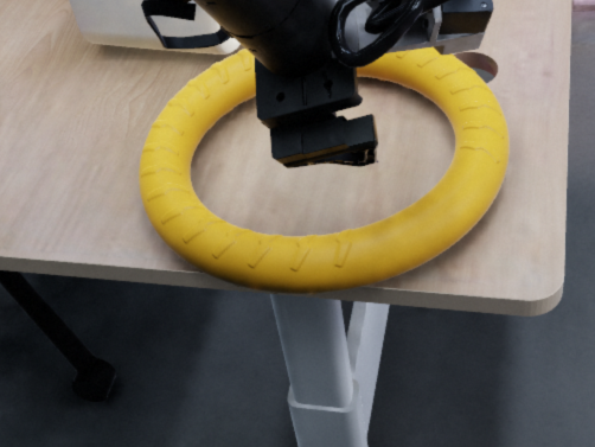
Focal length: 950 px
Looking through the camera, the office chair at column 100, row 375 is about 1309 mm away.
Looking through the camera, the yellow ring at column 173, row 216 is about 672 mm away.
Looking through the camera, the surface at column 170, row 199 is about 683 mm away.
Looking through the camera, the surface at column 190, row 109 is about 759 mm away.
Looking through the camera, the surface at column 356, row 388 is about 841 mm away.
Looking through the camera, the surface at column 120, row 122 is about 820 mm away.
The depth of the surface at column 537, row 78 is 792 mm.
